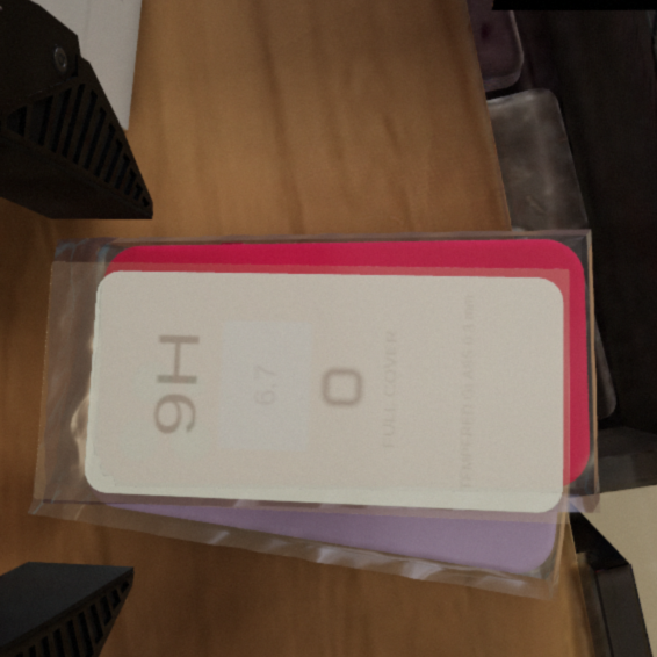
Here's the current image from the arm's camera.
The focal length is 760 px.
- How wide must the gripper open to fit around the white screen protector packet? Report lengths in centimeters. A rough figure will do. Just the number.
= 8
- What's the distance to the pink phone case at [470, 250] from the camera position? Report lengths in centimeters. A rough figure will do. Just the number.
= 25
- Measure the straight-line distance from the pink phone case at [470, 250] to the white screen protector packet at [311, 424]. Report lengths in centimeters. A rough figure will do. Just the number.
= 8
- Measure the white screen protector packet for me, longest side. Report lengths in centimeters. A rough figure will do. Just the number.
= 17
